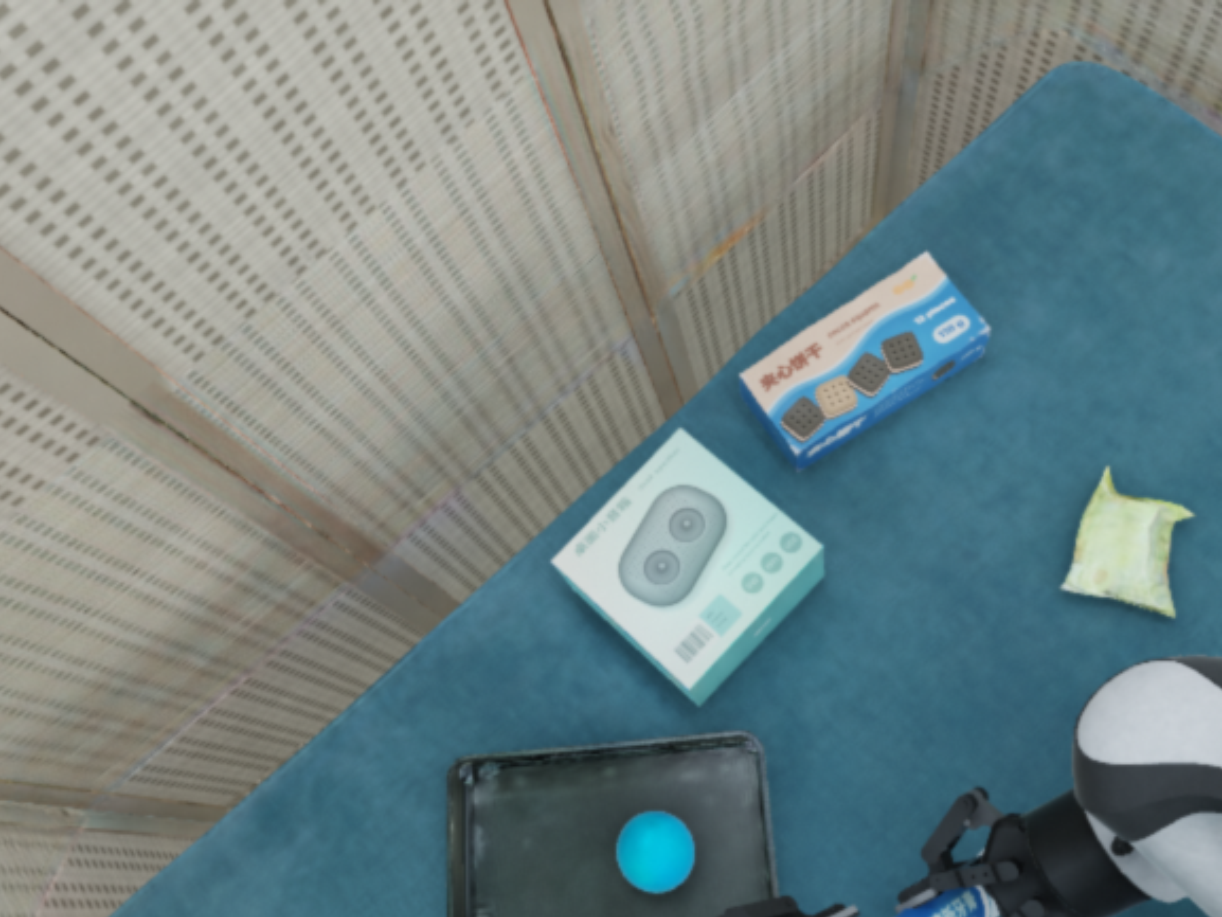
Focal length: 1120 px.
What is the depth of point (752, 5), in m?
1.195
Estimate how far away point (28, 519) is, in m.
1.009
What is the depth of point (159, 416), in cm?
100.3
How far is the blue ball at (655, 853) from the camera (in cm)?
87.4
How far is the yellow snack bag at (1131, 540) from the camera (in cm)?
94.6
